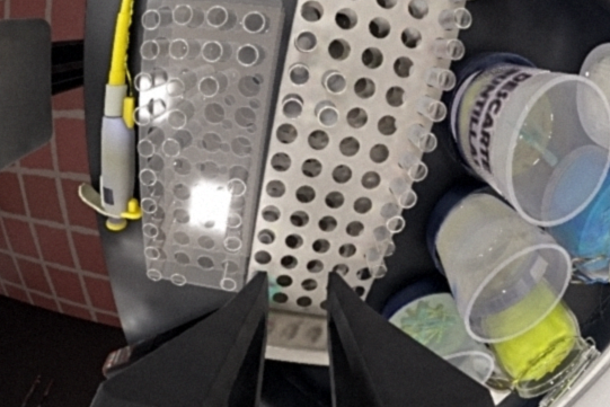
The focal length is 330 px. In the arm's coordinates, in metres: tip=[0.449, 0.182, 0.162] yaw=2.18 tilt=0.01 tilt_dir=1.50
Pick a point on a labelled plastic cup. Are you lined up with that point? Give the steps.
Labelled plastic cup: pixel (557, 157)
Where the gripper would land: (298, 178)
Gap right in the picture ≈ 0.204 m
Gap up in the picture ≈ 0.022 m
Picture right, in the arm's axes = (cos(yaw), sin(yaw)) = (cos(2.18), sin(2.18)) = (-0.572, 0.820)
Picture up, in the arm's axes = (-sin(yaw), cos(yaw)) = (-0.820, -0.572)
Move = gap right × picture right + gap up × picture up = 0.204 × (-0.572, 0.820) + 0.022 × (-0.820, -0.572) = (-0.135, 0.155) m
Target = tip + move = (0.449, 0.182) + (-0.135, 0.155) = (0.314, 0.337) m
Distance to move = √((-0.135)² + 0.155²) = 0.206 m
Lined up (within 0.02 m)? 0.206 ≥ 0.02, so no
